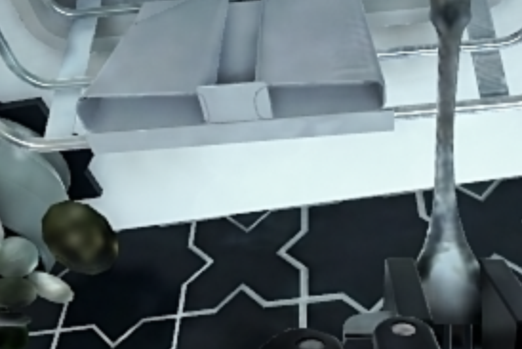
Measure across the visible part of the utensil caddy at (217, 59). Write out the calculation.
Actual size: about 14.9 cm
Endpoints: (101, 68), (375, 47)
Apparent size = sqrt((375 - 101)^2 + (68 - 47)^2) = 275 px
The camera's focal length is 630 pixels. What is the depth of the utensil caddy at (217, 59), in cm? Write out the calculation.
Distance = focal length * actual size / apparent size = 630 * 14.9 / 275 = 34.1 cm
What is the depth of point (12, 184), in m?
0.443
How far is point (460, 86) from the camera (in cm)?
49.0
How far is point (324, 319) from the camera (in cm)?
50.4
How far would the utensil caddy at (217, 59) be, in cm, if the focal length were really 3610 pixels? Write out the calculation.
Distance = focal length * actual size / apparent size = 3610 * 14.9 / 275 = 195.6 cm
